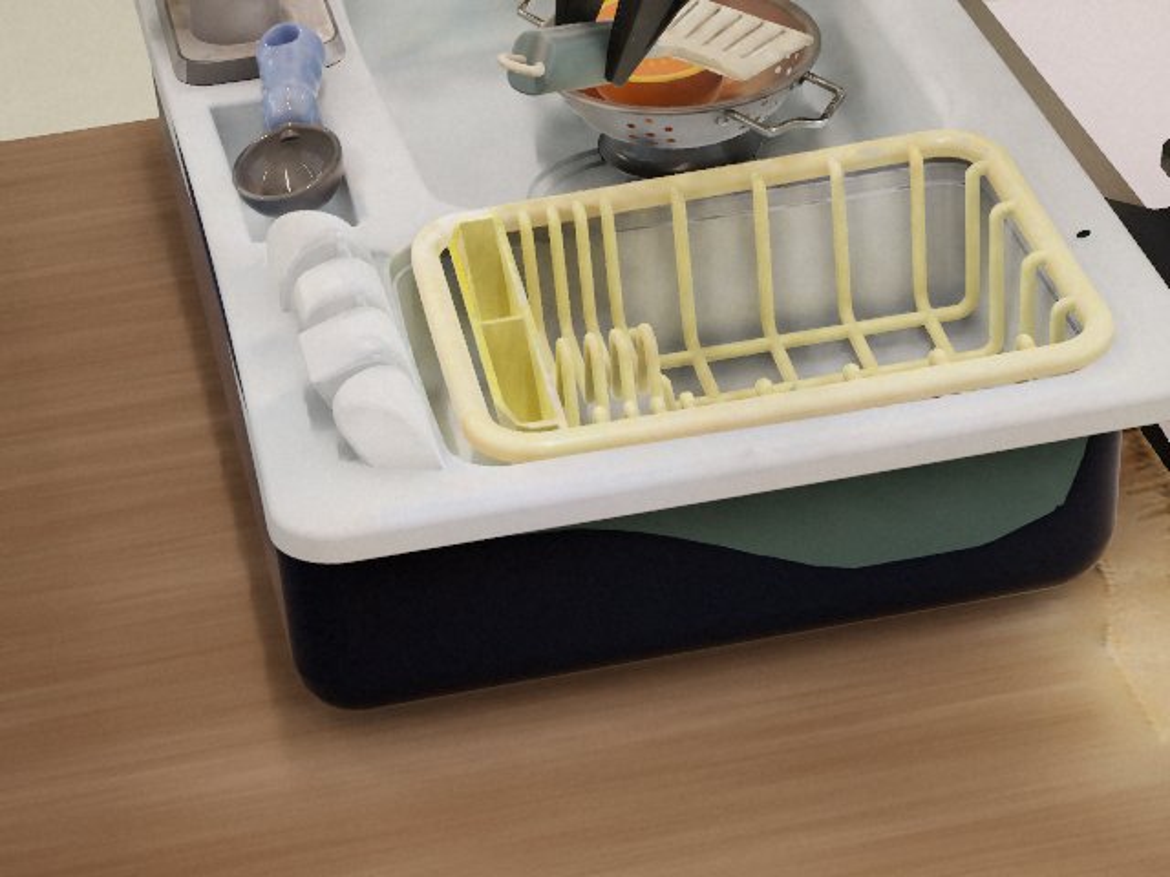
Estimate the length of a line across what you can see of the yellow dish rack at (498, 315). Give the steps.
Physical size ~ 18.9 cm
Opposite edges: (435, 350), (1065, 241)
Apparent size = sqrt((1065 - 435)**2 + (350 - 241)**2) = 639 px
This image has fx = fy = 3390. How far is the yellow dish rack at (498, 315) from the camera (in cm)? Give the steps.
Distance = focal length * physical size / apparent size = 3390 * 18.9 / 639 = 100.3 cm
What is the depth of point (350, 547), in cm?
90.7
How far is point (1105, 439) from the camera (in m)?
0.972
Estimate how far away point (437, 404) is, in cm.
105.2
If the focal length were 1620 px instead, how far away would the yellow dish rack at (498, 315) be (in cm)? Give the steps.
Distance = focal length * physical size / apparent size = 1620 * 18.9 / 639 = 47.9 cm
